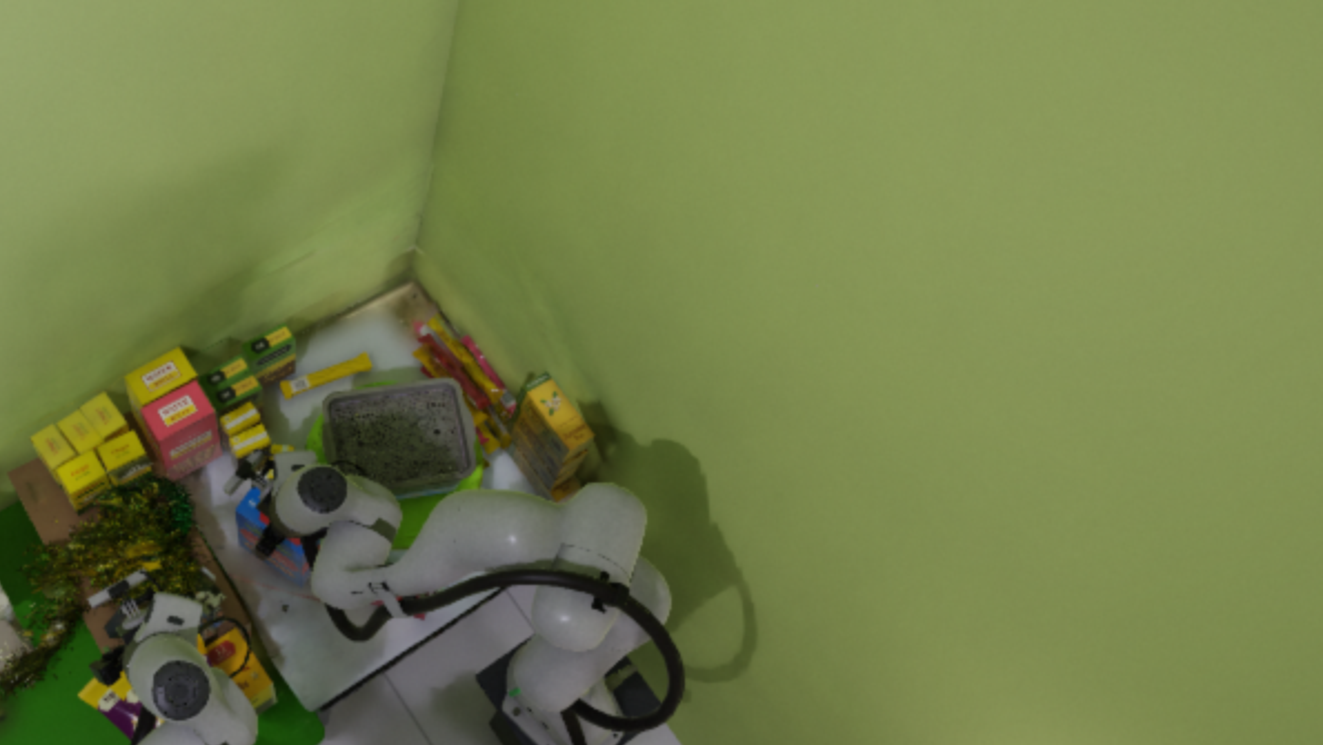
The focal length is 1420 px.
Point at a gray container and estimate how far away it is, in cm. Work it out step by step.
Location: (330, 441)
Edge pixels: (322, 445), (473, 426)
Apparent size = sqrt((473 - 322)^2 + (445 - 426)^2) = 152 px
Real size: about 26.1 cm
Distance from the camera = focal length * real size / apparent size = 1420 * 26.1 / 152 = 243.8 cm
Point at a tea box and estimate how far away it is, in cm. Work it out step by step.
Location: (556, 434)
Edge pixels: (527, 382), (580, 452)
Apparent size = sqrt((580 - 527)^2 + (452 - 382)^2) = 88 px
Real size: about 14.8 cm
Distance from the camera = focal length * real size / apparent size = 1420 * 14.8 / 88 = 238.8 cm
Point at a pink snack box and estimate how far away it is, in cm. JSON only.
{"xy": [178, 448], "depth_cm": 241.1}
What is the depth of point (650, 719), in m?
1.993
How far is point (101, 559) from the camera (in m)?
2.294
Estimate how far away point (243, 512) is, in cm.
231.6
